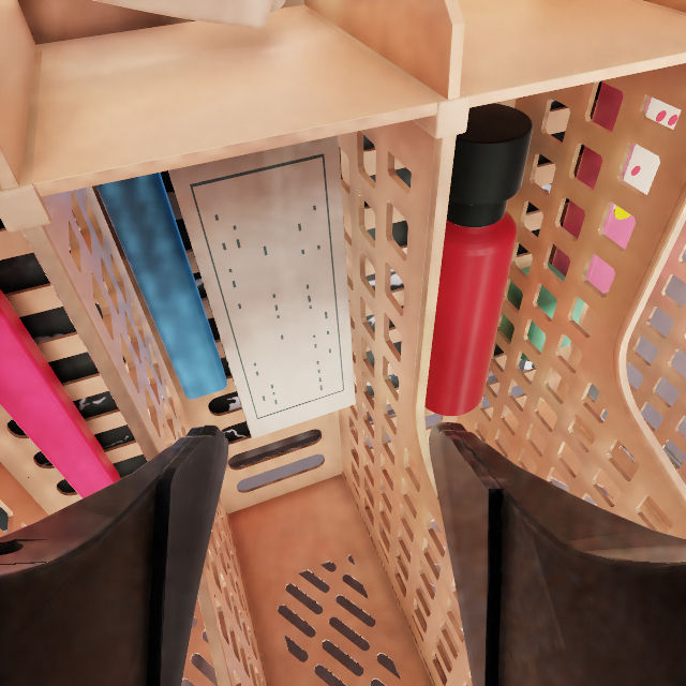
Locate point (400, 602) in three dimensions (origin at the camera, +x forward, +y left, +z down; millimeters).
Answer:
(291, -31, 140)

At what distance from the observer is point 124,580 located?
9.0cm

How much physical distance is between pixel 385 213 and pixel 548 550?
103 millimetres

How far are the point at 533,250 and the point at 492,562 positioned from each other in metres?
0.16

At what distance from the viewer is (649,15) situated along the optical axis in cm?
13.8

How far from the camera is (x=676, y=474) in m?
0.19

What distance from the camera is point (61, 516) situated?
0.09m

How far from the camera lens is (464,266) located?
212 millimetres

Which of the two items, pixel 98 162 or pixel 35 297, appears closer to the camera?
pixel 98 162

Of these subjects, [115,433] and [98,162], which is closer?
[98,162]

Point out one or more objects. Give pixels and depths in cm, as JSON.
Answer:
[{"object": "white box", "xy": [232, 209], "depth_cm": 14.3}, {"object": "blue container", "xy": [168, 289], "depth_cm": 18.4}]

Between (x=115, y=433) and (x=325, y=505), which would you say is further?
(x=325, y=505)

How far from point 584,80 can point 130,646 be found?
0.14 meters

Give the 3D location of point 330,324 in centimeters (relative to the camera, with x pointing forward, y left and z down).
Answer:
(18.5, 0.4, -0.6)

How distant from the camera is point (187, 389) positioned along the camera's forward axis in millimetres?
218

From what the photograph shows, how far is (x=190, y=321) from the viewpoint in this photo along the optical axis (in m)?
0.20

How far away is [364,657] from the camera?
0.903ft

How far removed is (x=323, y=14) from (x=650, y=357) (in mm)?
316
